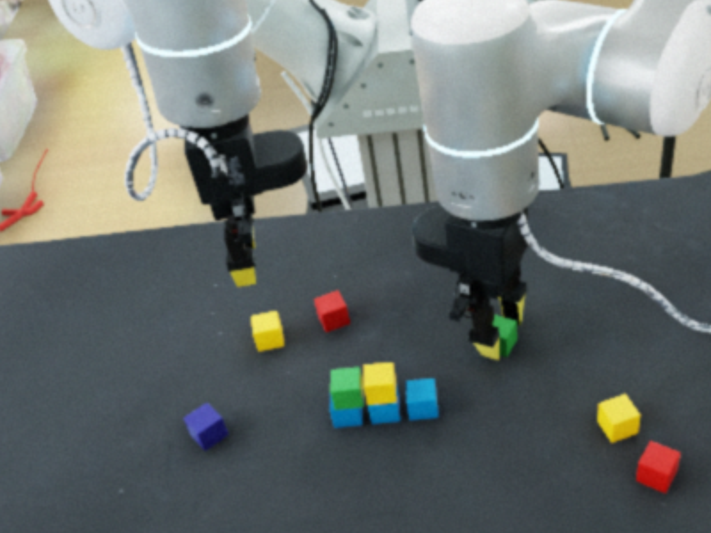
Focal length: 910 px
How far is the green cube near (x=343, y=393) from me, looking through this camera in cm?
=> 91
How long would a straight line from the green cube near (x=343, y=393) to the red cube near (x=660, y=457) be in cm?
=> 31
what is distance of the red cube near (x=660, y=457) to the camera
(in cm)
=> 83
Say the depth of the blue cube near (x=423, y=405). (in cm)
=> 92
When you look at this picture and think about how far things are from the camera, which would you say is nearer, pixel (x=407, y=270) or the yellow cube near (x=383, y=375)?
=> yellow cube near (x=383, y=375)
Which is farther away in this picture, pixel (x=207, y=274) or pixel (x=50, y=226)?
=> pixel (x=50, y=226)
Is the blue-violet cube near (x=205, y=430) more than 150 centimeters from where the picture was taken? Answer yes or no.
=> no
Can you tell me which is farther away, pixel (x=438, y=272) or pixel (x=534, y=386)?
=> pixel (x=438, y=272)
